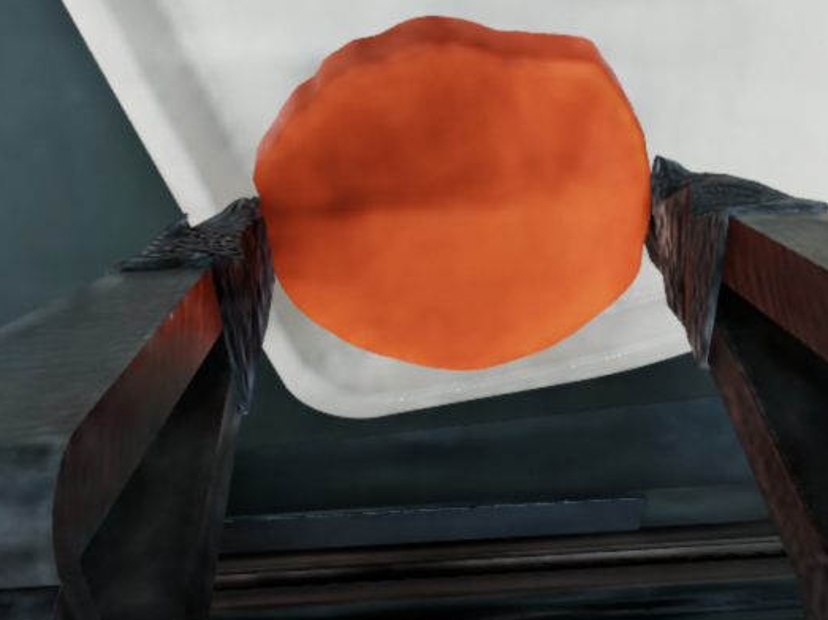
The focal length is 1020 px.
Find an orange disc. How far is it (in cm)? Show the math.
Position in the image: (485, 239)
Edge pixels: (255, 164), (648, 223)
Size in pixels = sqrt((648 - 255)^2 + (223 - 164)^2) = 397 px
Physical size ≈ 5.5 cm
Depth = focal length * physical size / size in pixels = 1020 * 5.5 / 397 = 14.1 cm
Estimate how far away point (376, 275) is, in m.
0.15
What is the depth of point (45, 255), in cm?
21.8
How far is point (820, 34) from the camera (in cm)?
19.3
